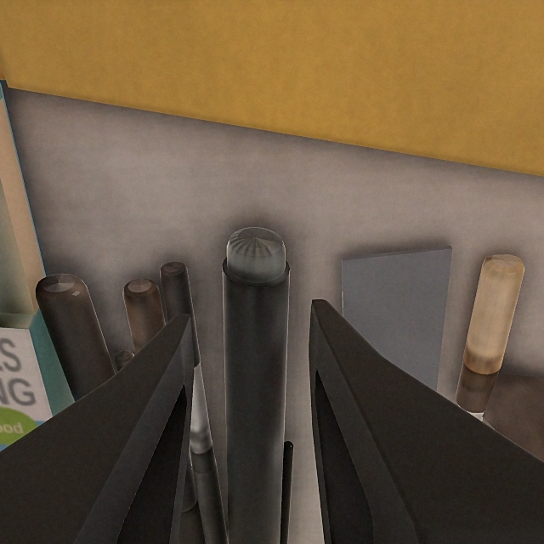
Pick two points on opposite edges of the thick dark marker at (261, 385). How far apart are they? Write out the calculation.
True size ≈ 1.5 cm
Edge pixels: (225, 386), (285, 385)
Size in pixels = √((285 - 225)² + (386 - 385)²) = 60 px
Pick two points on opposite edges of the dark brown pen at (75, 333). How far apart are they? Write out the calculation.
True size ≈ 1.2 cm
Edge pixels: (51, 342), (99, 325)
Size in pixels = √((99 - 51)² + (342 - 325)²) = 51 px
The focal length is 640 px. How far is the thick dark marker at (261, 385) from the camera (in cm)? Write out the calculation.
Depth = focal length × true size / size in pixels = 640 × 1.5 / 60 = 16.0 cm
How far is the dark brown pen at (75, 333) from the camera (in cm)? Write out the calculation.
Depth = focal length × true size / size in pixels = 640 × 1.2 / 51 = 15.1 cm
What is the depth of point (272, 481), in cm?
17.9
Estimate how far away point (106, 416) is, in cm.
8.2
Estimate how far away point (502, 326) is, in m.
0.15
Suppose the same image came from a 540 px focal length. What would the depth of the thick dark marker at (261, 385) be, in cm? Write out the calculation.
Depth = focal length × true size / size in pixels = 540 × 1.5 / 60 = 13.5 cm
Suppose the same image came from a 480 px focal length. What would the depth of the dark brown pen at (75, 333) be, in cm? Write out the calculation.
Depth = focal length × true size / size in pixels = 480 × 1.2 / 51 = 11.3 cm
